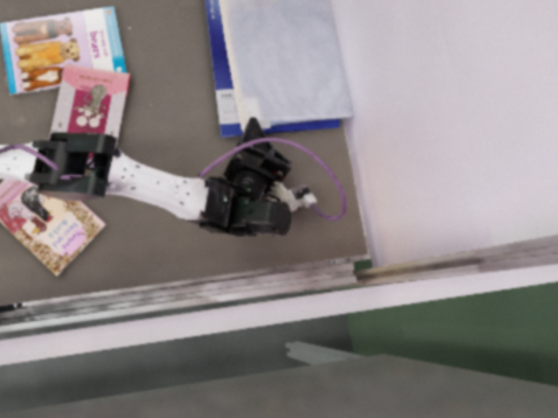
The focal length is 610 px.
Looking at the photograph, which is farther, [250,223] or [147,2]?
[147,2]

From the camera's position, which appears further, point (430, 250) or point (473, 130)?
point (430, 250)

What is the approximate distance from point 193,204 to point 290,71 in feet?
1.364

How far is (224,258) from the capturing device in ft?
3.744

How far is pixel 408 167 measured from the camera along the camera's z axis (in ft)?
3.415

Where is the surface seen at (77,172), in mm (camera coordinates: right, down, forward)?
(-298, -53, 865)

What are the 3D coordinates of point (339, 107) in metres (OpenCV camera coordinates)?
(0.119, -0.206, 1.231)

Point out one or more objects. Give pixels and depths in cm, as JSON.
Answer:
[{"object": "blue binder", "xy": [219, 49], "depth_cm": 119.1}, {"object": "translucent binder", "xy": [285, 58], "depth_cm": 121.9}]

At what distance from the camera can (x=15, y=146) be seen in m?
0.853

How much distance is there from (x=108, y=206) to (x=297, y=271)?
0.383m

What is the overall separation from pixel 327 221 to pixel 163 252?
1.050 feet

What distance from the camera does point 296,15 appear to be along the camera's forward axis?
4.075ft

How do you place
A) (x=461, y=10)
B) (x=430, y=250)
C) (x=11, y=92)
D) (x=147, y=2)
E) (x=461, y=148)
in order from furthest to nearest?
(x=147, y=2) > (x=11, y=92) > (x=430, y=250) > (x=461, y=148) > (x=461, y=10)

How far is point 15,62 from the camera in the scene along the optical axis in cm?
111.4

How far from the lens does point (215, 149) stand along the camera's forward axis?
1.172 meters

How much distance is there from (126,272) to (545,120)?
727 mm

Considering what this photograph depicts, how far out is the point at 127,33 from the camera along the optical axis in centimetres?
117.5

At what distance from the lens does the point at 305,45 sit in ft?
4.053
